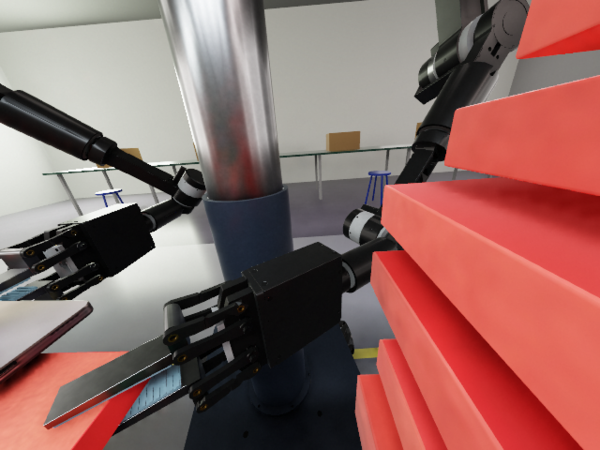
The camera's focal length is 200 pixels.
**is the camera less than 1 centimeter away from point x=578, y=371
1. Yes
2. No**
2

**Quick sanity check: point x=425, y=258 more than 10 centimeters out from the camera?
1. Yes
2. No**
2

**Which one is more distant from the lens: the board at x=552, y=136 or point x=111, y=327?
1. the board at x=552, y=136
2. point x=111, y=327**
2

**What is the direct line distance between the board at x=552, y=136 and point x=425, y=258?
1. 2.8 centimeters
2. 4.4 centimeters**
2

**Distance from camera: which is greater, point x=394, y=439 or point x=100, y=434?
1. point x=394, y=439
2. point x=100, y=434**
2

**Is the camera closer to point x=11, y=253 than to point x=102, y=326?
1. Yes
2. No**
1

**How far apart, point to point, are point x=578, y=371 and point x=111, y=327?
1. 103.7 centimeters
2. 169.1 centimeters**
2

